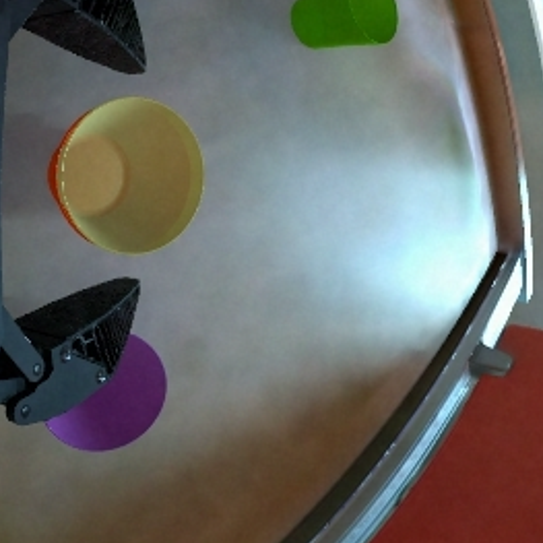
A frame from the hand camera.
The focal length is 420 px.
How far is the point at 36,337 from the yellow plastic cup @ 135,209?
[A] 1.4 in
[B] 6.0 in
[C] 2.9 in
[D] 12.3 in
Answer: B
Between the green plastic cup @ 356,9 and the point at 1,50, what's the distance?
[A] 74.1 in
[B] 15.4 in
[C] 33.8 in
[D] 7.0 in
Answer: B
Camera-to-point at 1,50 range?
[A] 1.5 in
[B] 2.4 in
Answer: B
